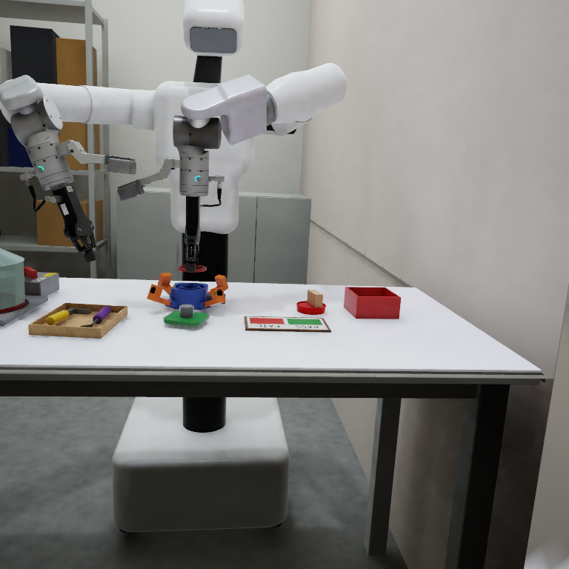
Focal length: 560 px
The nearer to the camera, of the lid seen at column 179, row 318 and the tester seen at column 49, row 281, is the lid.
The distance between the lens and the spot at column 497, row 134 is 107.3 cm.
From the viewpoint of this photo, the housing seen at column 203, row 301 is 113.4 cm away.
The spot at column 324, row 527 sits 165.3 cm from the camera.
Looking through the camera, the card seen at column 314, row 325 is about 104.9 cm away.
The spot at column 315, row 70 sits 119.2 cm from the camera.
The hex key seen at column 72, row 311 is at a depth of 102.9 cm.
